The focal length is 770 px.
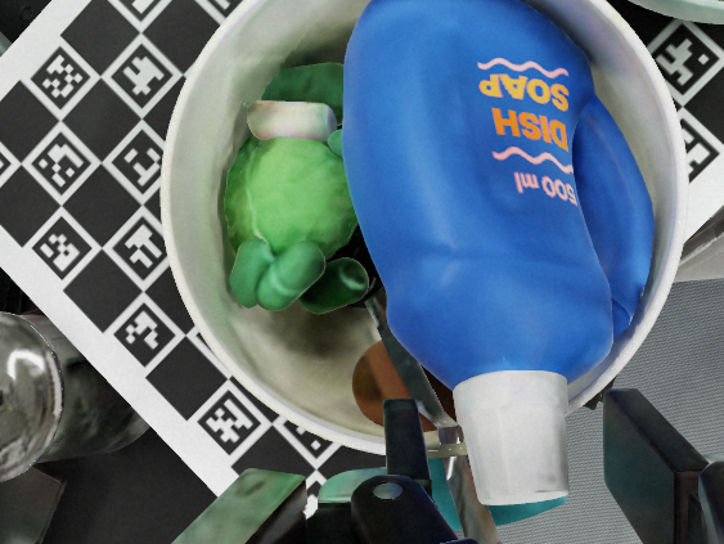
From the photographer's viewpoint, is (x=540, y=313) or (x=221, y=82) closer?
(x=540, y=313)

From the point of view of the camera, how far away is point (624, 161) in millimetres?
192

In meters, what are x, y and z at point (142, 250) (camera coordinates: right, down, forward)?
(-0.072, -0.007, 0.250)

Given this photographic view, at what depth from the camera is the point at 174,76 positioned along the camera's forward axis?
0.802 ft

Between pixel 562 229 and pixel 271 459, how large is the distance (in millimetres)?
129

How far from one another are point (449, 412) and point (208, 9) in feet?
0.480

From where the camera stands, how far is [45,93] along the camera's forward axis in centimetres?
25.0

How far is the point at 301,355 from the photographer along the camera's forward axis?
0.230 meters

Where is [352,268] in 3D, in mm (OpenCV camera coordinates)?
(-3, -1, 224)

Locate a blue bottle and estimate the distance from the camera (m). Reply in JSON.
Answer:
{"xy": [498, 223], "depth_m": 0.165}

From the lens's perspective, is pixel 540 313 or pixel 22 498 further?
pixel 22 498

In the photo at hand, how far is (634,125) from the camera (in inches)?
7.84

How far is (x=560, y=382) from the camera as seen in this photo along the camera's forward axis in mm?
164

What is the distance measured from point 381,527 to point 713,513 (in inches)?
1.88

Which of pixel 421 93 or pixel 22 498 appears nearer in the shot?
pixel 421 93

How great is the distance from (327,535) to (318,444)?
12.8cm

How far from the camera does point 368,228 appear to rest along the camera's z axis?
0.184m

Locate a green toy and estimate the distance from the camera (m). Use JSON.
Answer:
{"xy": [293, 219], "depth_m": 0.207}

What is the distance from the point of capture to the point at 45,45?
24.9 centimetres
